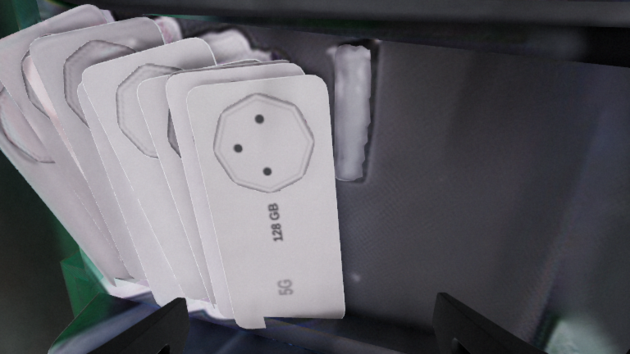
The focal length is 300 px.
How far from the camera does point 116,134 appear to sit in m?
0.177

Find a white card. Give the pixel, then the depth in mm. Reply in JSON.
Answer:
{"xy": [266, 121], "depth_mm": 162}

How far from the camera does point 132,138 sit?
177 millimetres

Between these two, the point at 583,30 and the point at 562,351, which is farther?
the point at 562,351

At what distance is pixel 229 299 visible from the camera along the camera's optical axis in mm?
204

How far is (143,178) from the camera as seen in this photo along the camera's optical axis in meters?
0.186

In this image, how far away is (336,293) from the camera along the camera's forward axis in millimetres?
199

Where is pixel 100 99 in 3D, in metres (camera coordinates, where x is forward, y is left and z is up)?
(0.171, 0.122, 0.044)

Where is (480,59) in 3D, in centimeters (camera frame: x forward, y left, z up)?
(13.8, -7.6, 5.4)

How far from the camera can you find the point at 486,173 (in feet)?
0.505

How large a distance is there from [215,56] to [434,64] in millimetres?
116

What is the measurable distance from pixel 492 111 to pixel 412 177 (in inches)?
1.95

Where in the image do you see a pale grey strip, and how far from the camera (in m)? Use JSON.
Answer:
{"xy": [357, 105], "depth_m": 0.158}

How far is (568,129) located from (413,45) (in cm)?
8.1

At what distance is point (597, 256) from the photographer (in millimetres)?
154

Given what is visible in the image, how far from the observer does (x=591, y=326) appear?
16.8 centimetres

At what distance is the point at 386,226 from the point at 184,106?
0.437 ft

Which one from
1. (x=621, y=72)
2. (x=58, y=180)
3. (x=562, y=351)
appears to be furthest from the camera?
(x=58, y=180)

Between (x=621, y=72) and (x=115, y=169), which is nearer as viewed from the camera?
(x=621, y=72)
